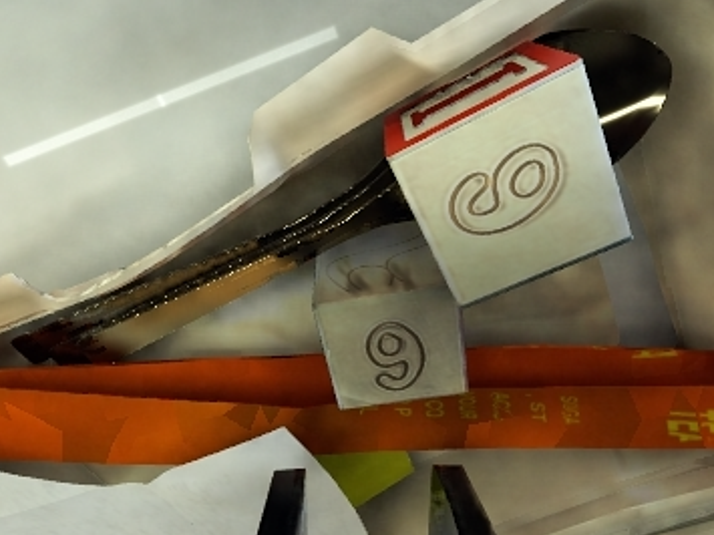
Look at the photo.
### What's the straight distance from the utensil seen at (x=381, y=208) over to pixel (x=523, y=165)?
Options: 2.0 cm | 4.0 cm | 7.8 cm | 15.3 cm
4.0 cm

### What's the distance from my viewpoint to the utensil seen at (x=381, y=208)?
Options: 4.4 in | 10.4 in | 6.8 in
4.4 in

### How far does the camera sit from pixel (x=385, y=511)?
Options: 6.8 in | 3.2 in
6.8 in

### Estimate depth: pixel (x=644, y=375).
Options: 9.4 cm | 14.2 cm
14.2 cm

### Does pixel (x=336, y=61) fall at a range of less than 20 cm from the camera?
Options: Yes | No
Yes

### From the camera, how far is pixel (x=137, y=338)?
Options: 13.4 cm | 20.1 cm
13.4 cm

